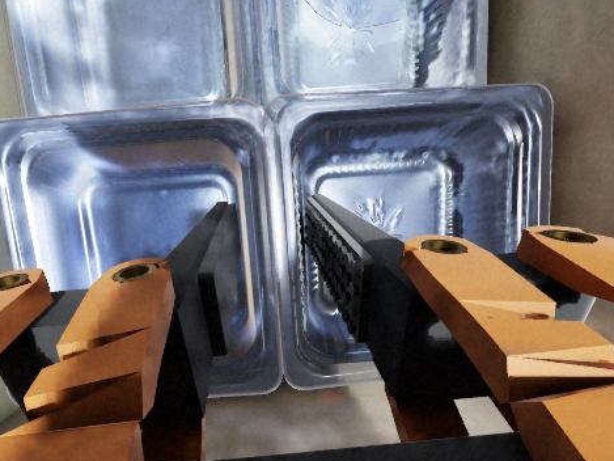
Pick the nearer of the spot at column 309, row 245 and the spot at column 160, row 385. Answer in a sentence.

The spot at column 160, row 385 is closer.

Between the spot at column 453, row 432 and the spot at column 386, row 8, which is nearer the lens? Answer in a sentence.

That would be the spot at column 453, row 432.

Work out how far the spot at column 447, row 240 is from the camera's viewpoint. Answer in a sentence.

That's 46 mm.

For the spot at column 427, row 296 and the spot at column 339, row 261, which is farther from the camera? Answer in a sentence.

The spot at column 339, row 261, it's more distant.

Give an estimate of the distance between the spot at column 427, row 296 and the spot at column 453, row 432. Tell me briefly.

Around 25 mm, point to point.

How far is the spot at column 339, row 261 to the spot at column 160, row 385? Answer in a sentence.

I'd say 46 mm.

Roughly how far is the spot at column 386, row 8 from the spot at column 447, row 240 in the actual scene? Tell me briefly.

Straight line: 168 mm.

